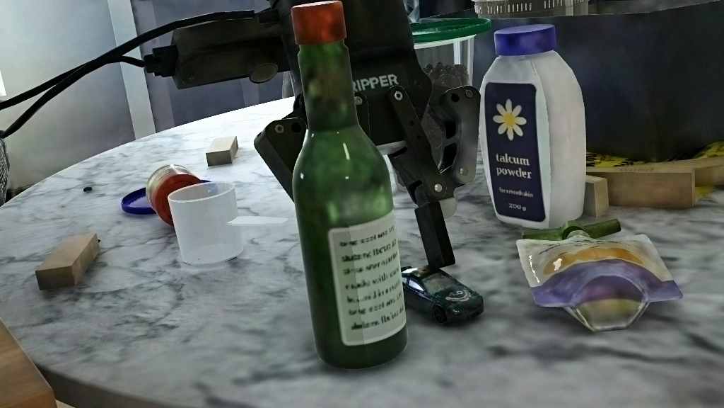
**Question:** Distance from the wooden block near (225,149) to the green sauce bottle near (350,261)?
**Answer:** approx. 527mm

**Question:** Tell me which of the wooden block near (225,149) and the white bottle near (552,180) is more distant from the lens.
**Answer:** the wooden block

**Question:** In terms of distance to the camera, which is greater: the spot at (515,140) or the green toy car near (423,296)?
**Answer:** the spot at (515,140)

